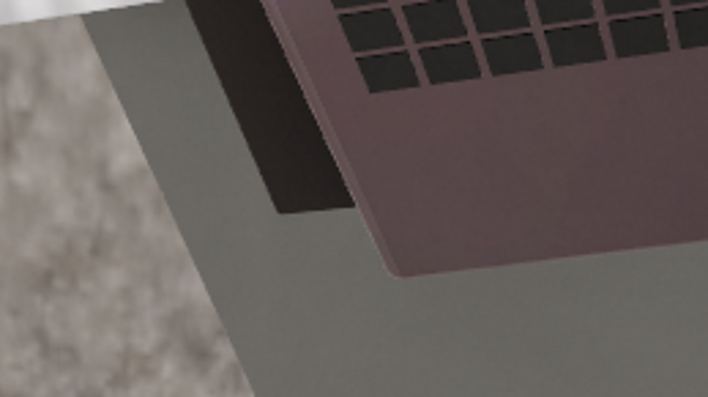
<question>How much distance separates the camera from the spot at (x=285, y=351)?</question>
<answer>About 92.5cm from the camera.</answer>
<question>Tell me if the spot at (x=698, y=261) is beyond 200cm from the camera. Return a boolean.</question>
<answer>False</answer>
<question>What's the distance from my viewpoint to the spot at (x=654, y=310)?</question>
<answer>It's about 88.0cm away.</answer>
